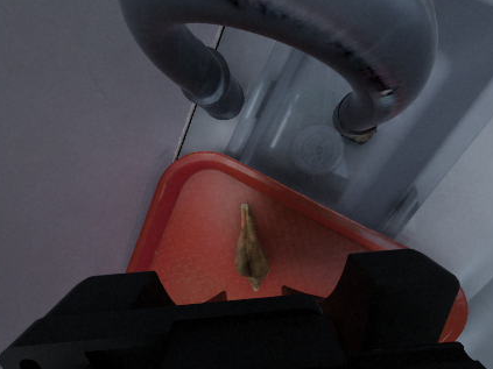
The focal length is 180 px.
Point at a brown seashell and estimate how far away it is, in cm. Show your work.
Location: (256, 260)
Edge pixels: (234, 252), (259, 243)
Size in the image = √((259 - 234)² + (252 - 243)²) = 27 px
Actual size ≈ 2.5 cm
Distance = focal length × actual size / size in the image = 180 × 2.5 / 27 = 16.7 cm
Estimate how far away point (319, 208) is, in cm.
15.2
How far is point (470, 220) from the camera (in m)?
0.152
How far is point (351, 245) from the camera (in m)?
0.167
